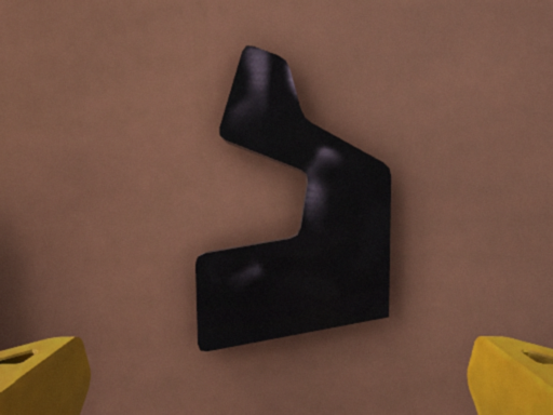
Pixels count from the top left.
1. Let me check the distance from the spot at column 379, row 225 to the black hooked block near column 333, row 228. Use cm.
1.5 cm
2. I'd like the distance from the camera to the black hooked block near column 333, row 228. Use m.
0.135 m
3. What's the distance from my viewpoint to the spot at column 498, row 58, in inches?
5.7 in
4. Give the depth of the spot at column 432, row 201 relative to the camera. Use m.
0.144 m
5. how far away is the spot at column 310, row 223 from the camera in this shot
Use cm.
13.5 cm
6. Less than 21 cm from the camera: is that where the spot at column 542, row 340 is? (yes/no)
yes
